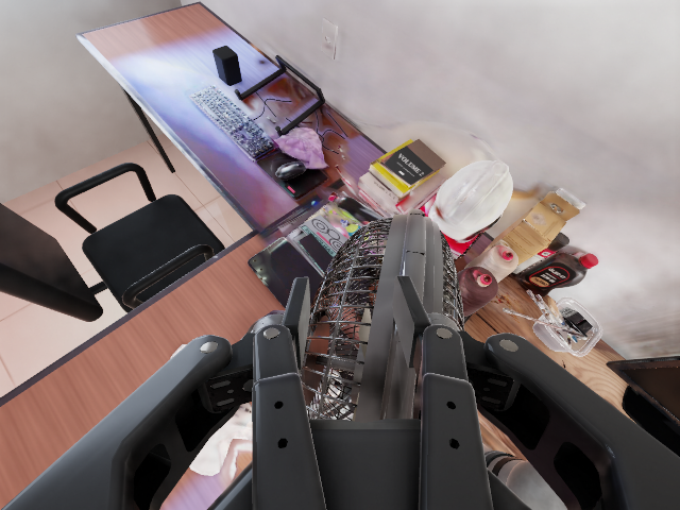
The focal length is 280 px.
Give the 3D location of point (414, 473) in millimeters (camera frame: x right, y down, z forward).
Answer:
(16, 45, 59)

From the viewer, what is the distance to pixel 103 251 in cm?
131.1

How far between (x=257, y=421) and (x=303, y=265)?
0.879 m

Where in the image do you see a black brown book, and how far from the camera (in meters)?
(420, 160), 1.061 meters

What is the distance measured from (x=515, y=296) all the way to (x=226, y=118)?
138.2 centimetres

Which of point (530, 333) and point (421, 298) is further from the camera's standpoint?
point (530, 333)

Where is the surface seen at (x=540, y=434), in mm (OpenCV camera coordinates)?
(60, 54, 85)

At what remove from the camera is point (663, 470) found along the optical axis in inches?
2.21

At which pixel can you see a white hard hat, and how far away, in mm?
(482, 184), 801 mm

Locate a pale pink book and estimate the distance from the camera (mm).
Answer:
(391, 207), 1015 mm

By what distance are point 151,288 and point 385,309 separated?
1.359 m

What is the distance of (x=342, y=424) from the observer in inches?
2.73

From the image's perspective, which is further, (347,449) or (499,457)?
(499,457)

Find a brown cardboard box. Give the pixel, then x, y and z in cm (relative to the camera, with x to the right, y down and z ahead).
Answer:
(517, 237), at (56.1, -5.5, 89.2)

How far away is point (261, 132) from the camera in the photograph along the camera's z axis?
3.903 feet

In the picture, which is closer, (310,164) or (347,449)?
(347,449)

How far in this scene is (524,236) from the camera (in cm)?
87.4

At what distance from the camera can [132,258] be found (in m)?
1.312

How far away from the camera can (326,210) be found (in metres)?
1.060

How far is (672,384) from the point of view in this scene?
0.818m
